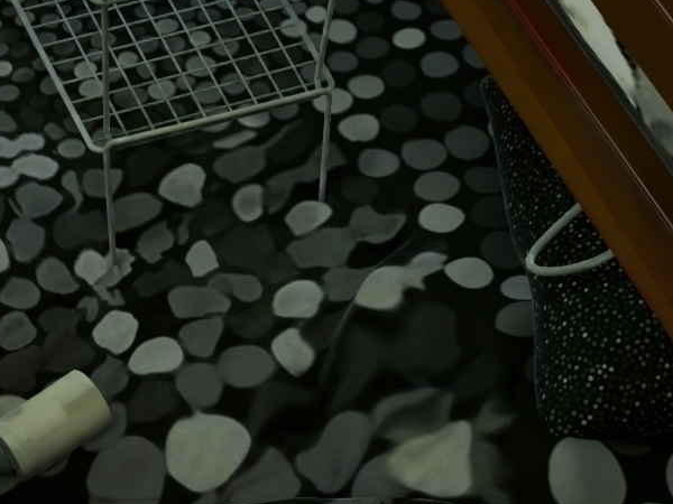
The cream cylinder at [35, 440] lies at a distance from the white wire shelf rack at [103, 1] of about 40 centimeters.
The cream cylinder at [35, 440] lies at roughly 256 centimeters from the camera.
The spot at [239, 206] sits 279 centimeters from the camera.
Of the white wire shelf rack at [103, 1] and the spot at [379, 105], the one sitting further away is the spot at [379, 105].
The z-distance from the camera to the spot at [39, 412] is 257 centimeters.
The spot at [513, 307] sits 267 centimeters from the camera.
